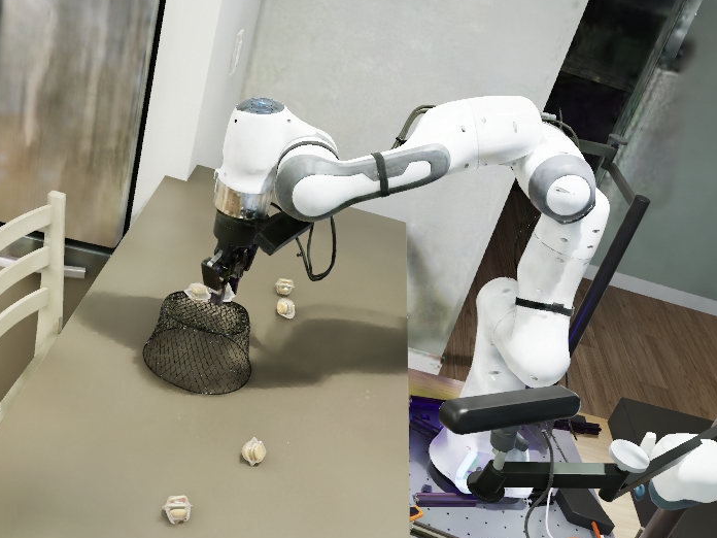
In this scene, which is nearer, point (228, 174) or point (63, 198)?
point (228, 174)

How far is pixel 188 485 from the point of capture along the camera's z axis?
121.3 centimetres

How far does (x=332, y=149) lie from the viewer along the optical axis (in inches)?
47.72

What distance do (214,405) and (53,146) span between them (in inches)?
36.85

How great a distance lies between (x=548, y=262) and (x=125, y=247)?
89.9cm

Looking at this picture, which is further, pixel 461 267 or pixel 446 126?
pixel 461 267

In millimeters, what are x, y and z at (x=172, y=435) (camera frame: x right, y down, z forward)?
(-297, 266, 1293)

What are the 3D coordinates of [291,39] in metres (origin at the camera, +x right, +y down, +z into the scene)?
(-0.214, -0.730, 2.569)

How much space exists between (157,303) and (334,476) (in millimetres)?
523

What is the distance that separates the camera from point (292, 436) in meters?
1.36

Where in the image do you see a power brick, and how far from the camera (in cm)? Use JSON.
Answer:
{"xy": [588, 511], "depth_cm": 161.7}

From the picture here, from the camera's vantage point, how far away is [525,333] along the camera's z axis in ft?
4.53

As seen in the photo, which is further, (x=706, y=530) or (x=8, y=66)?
(x=8, y=66)

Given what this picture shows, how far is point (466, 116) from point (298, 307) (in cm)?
65.6

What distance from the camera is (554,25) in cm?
248.9

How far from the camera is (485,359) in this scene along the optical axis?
150.6cm

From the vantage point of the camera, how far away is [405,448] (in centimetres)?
141.6

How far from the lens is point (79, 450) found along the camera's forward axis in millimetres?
1216

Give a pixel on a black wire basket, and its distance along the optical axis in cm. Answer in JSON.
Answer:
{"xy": [223, 330], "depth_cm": 138.7}
